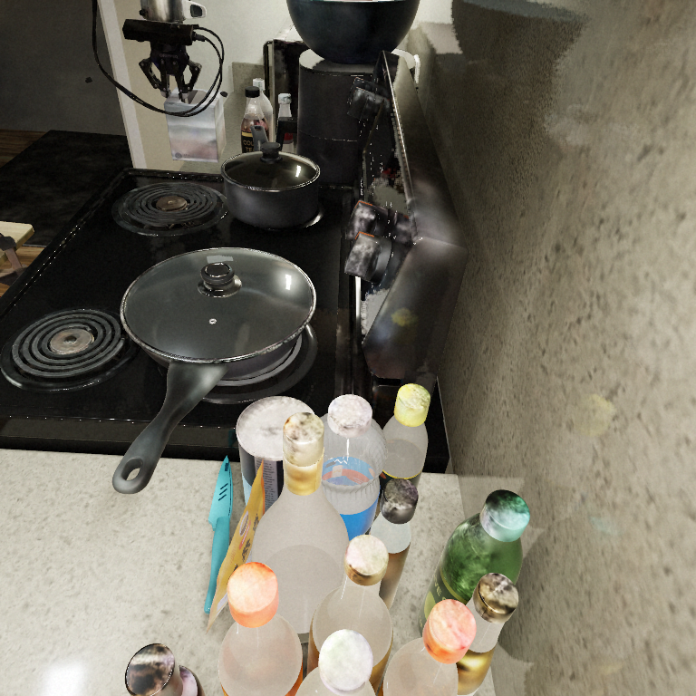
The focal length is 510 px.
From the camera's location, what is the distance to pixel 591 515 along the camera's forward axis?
0.334 m

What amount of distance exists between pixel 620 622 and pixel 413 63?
1143mm

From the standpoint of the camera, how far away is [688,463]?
0.813 feet

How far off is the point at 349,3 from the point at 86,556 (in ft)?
3.315

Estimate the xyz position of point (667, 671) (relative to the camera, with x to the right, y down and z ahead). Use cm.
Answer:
(15.9, 16.1, 25.3)

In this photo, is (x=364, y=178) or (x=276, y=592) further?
(x=364, y=178)

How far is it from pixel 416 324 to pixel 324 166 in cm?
78.5

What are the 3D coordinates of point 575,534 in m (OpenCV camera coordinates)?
(0.158, 0.129, 0.354)

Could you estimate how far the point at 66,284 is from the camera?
0.848 m

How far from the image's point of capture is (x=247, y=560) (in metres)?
0.499

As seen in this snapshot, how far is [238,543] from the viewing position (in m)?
0.453

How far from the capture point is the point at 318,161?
1184 millimetres

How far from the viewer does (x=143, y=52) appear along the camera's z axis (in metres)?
1.808

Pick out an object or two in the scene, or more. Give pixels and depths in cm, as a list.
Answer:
- bottle (437, 665): 31.4 cm
- black frying pan (178, 397): 57.2 cm
- cookware (217, 291): 68.6 cm

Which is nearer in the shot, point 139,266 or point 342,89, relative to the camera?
point 139,266

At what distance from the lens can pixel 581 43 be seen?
39.0 centimetres

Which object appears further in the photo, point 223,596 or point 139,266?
point 139,266

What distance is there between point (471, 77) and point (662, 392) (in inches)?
24.24
